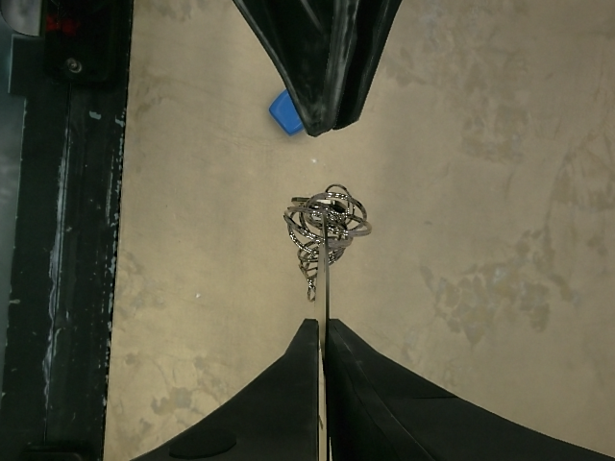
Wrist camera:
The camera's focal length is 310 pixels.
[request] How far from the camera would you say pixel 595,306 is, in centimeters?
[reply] Pixel 595,306 sits about 39.1 centimeters away.
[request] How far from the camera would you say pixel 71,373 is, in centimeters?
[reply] Pixel 71,373 sits about 36.2 centimeters away.
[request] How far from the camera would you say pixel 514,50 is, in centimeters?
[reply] Pixel 514,50 sits about 39.0 centimeters away.
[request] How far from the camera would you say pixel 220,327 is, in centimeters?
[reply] Pixel 220,327 sits about 37.4 centimeters away.
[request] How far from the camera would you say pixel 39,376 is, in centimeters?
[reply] Pixel 39,376 sits about 35.8 centimeters away.
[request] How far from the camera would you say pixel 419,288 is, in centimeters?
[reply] Pixel 419,288 sits about 38.3 centimeters away.
